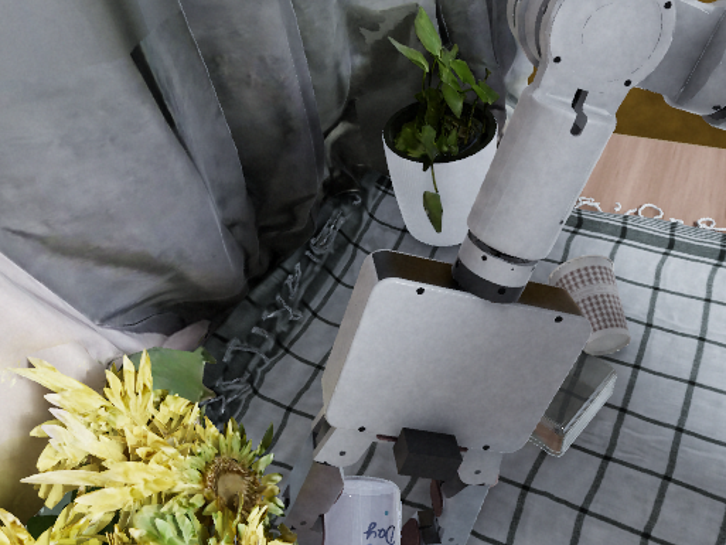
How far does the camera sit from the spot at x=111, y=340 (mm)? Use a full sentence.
Along the camera's viewing axis, the spot at x=111, y=340 is 637 millimetres out.

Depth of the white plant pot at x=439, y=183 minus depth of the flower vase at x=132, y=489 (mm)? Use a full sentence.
The camera's distance to the white plant pot at x=439, y=183 is greater than its distance to the flower vase at x=132, y=489 by 361 millimetres.

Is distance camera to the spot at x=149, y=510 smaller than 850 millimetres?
yes

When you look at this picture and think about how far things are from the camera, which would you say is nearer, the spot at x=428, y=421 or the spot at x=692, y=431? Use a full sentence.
Of the spot at x=428, y=421 and the spot at x=692, y=431, the lower depth value goes to the spot at x=428, y=421.

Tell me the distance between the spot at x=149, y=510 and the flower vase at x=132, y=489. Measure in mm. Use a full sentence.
The actual distance between the spot at x=149, y=510 and the flower vase at x=132, y=489 is close to 17 millimetres.

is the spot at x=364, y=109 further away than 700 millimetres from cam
yes

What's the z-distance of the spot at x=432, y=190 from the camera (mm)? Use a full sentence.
The distance from the camera to the spot at x=432, y=190 is 767 millimetres.

